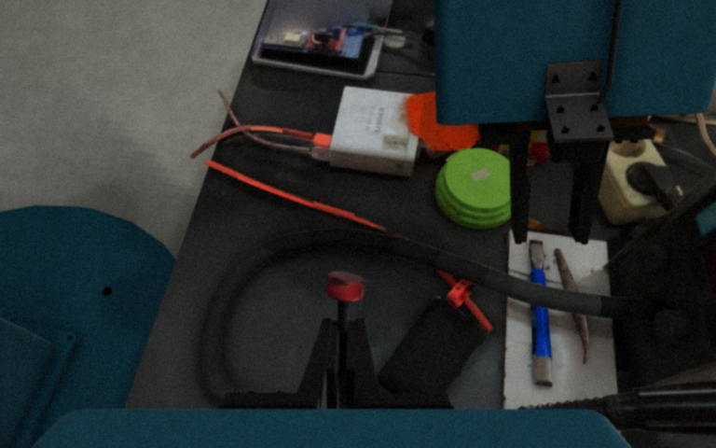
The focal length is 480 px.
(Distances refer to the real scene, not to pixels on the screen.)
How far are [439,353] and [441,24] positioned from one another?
0.255 meters

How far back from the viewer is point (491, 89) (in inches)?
10.20

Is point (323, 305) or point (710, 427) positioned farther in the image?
point (323, 305)

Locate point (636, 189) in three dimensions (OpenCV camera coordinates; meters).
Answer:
(0.257, -0.032, 0.442)

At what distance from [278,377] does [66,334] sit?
40.2 centimetres

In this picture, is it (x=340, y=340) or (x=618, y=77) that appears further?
(x=618, y=77)

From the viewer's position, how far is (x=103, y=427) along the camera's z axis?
0.113 meters

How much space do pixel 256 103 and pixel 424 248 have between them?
0.269m

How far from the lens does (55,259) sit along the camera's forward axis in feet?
2.302

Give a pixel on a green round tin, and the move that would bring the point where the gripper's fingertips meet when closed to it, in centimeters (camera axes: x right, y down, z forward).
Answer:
[461, 218], offset (10.5, -5.7, 24.8)

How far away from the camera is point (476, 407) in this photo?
0.383 m

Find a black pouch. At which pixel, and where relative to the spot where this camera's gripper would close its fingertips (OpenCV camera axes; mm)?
(431, 356), offset (66, 56, 185)

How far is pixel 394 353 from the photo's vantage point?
39.3cm

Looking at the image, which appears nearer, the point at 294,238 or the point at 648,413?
the point at 648,413

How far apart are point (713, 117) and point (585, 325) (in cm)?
31.5

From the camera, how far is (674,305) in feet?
1.130

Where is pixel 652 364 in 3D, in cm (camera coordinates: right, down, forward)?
(22.5, 10.8, 36.6)

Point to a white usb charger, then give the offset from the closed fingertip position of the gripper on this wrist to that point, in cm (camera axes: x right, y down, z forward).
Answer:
[368,146], offset (1.7, -12.9, 27.0)

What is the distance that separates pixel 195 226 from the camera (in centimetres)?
46.4

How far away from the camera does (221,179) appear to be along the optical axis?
19.34 inches
